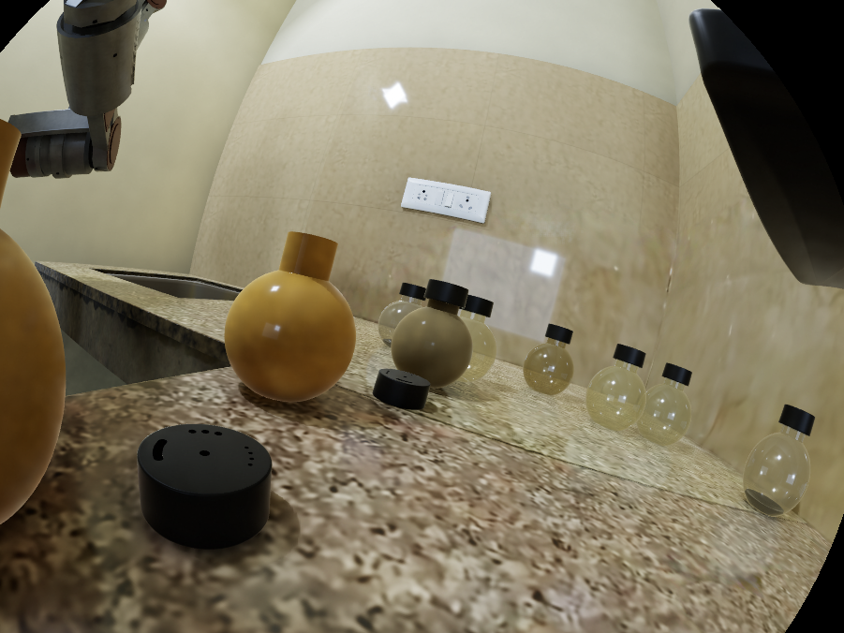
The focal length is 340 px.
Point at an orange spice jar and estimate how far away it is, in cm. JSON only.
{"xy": [279, 339], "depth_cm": 16.2}
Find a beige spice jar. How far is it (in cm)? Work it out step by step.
Position in the image: (416, 345)
Opposite edges: (399, 322), (470, 360)
Size in the image = √((470 - 399)² + (360 - 322)²) = 81 px
Physical size ≈ 7.6 cm
Distance = focal length × physical size / size in the image = 340 × 7.6 / 81 = 31.9 cm
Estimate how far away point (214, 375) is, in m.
0.198
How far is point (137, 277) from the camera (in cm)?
74.3
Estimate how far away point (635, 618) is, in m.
0.065
